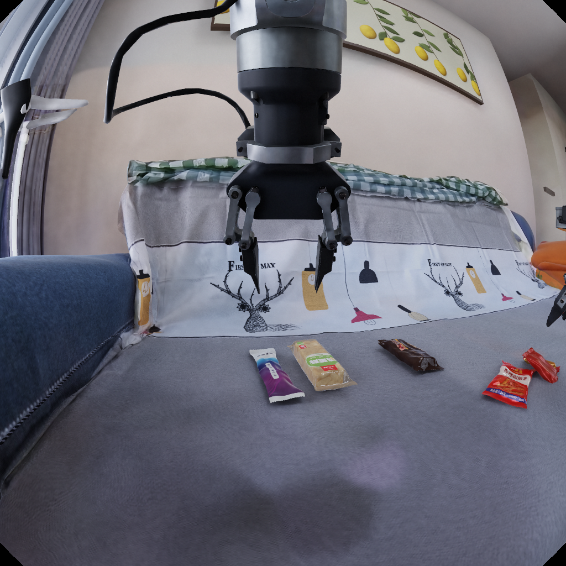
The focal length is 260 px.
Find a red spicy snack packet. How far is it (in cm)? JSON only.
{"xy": [501, 386], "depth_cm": 23.2}
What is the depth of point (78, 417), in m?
0.179
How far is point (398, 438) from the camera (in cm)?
19.6
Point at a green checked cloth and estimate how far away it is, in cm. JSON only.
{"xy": [378, 187], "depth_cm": 77.8}
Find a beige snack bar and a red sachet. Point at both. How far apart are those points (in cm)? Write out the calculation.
Beige snack bar: at (322, 375), depth ≈ 29.2 cm
Red sachet: at (538, 361), depth ≈ 24.0 cm
Offset in the image plane ≈ 31.8 cm
Depth offset = 29.2 - 24.0 = 5.2 cm
Straight-line distance = sqrt(offset in the image plane^2 + depth offset^2) = sqrt(31.8^2 + 5.2^2) = 32.2 cm
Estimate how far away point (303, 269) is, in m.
0.673
